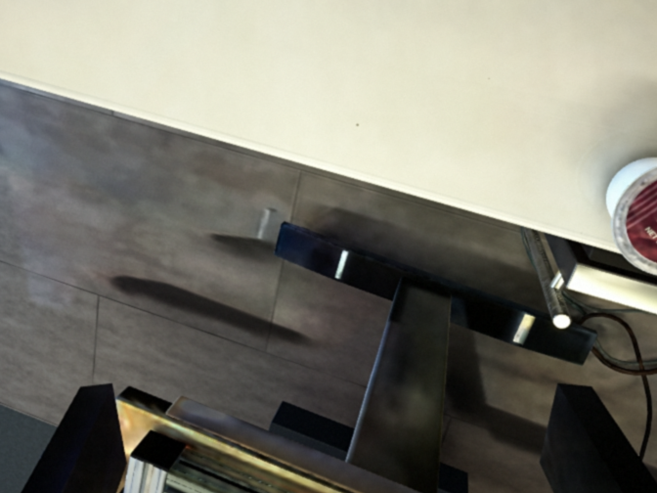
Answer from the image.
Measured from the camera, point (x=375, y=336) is 51.6 inches away.
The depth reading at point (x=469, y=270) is 47.7 inches.
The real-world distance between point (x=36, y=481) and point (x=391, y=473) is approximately 23.4 inches.
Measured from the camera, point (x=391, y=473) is 24.8 inches away.
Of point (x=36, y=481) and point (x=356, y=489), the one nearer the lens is point (x=36, y=481).
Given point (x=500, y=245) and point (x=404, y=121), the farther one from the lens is point (x=500, y=245).
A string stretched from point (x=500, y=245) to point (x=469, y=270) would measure 3.2 inches.
